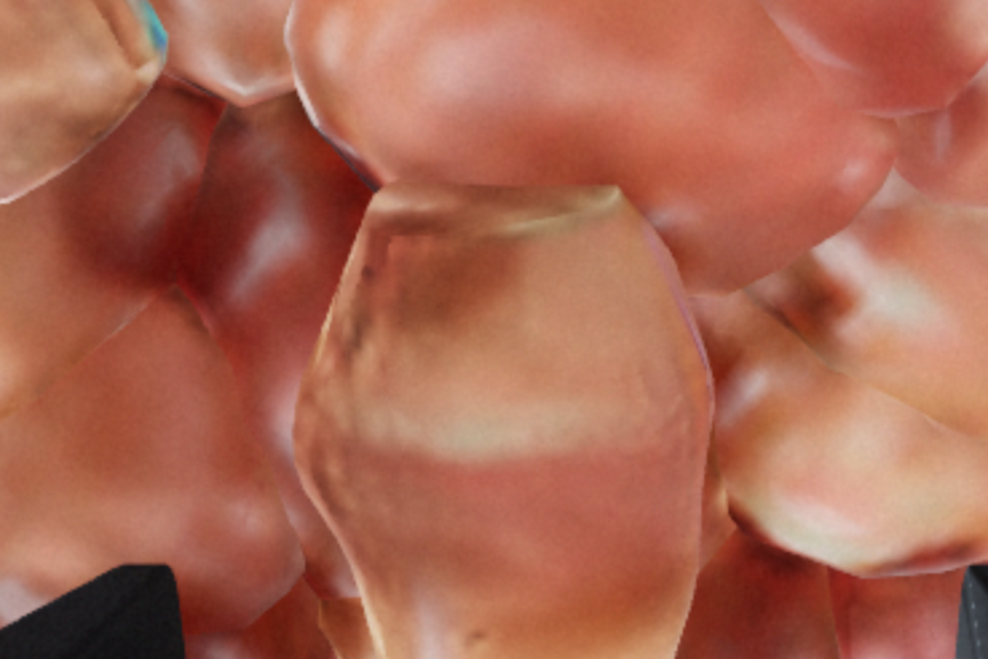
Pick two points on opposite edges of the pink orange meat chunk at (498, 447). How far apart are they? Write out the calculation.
Real size ~ 2.3 cm
Edges: (292, 443), (706, 453)
Size in the image = sqrt((706 - 292)**2 + (453 - 443)**2) = 414 px
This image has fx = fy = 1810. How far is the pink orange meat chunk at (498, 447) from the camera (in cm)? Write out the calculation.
Depth = focal length * real size / size in the image = 1810 * 2.3 / 414 = 10.1 cm
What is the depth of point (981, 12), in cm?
9.0
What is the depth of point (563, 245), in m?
0.094
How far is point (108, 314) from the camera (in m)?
0.111
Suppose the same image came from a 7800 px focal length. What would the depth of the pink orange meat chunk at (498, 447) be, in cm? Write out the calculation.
Depth = focal length * real size / size in the image = 7800 * 2.3 / 414 = 43.3 cm
